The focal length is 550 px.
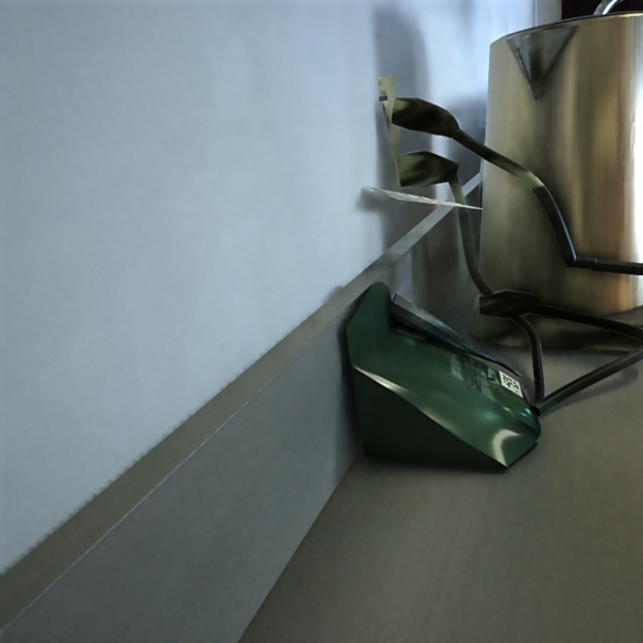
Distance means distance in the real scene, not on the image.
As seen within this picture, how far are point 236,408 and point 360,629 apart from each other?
112mm

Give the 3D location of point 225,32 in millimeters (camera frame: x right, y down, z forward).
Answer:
(-44, -132, 250)

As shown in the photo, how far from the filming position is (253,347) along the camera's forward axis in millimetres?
281

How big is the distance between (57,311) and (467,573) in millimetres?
216

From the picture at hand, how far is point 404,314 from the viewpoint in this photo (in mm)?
387

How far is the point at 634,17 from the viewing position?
1.281ft

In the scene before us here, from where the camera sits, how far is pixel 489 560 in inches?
10.53

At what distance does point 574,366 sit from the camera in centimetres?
43.3

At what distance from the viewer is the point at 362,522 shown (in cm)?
30.3

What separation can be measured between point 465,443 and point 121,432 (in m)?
0.205

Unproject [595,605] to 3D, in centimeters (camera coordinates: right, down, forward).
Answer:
(11.9, 12.3, 23.7)

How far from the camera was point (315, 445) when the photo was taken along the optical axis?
1.005 ft

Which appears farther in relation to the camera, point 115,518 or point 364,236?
point 364,236

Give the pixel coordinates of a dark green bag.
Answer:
(409, 417)

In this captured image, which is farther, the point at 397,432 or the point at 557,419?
the point at 557,419

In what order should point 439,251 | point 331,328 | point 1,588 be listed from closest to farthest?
point 1,588 < point 331,328 < point 439,251

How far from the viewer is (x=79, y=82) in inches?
7.13

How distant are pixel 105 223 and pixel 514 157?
35.7 cm

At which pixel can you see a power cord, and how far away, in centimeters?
(634, 268), 42.1 centimeters
